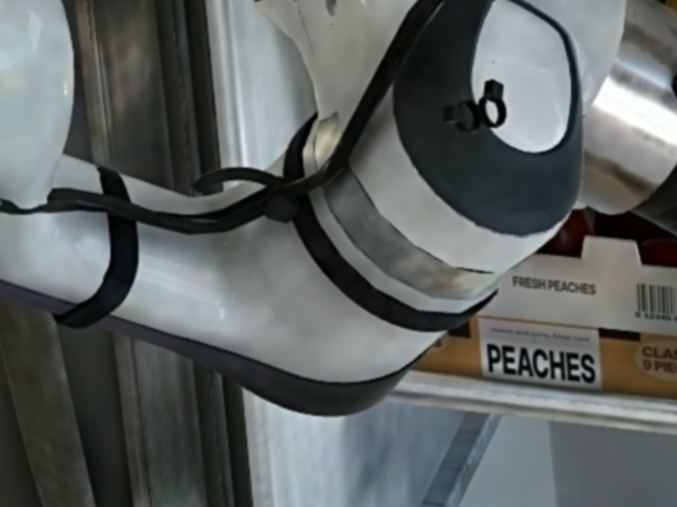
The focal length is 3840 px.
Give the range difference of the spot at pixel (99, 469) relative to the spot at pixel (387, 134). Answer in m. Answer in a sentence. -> Relative to the camera, the spot at pixel (99, 469) is deeper than the spot at pixel (387, 134) by 0.77 m.
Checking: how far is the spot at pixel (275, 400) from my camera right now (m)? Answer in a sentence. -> From the lens, the spot at pixel (275, 400) is about 1.51 m away.
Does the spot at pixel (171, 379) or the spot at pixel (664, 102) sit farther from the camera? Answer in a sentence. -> From the camera's viewpoint, the farther of the spot at pixel (171, 379) and the spot at pixel (664, 102) is the spot at pixel (171, 379).
